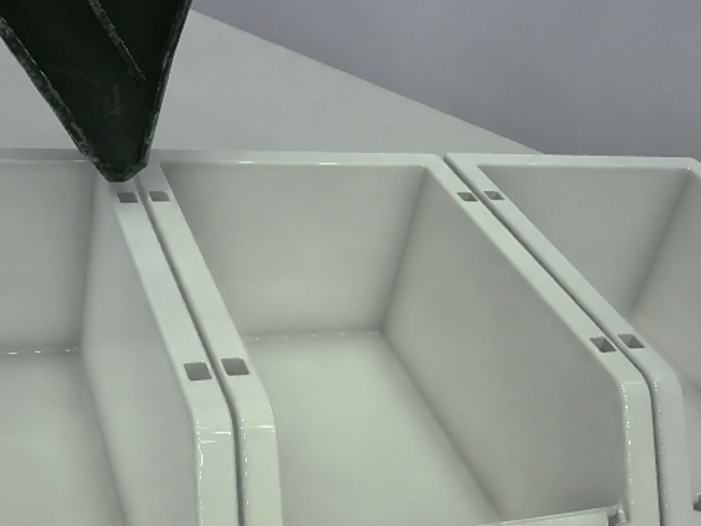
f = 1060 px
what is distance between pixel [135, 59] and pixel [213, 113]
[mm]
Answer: I get 297 millimetres.
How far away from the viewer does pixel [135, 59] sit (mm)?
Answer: 299 millimetres.
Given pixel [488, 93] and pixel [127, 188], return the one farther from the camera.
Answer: Farther: pixel [488, 93]
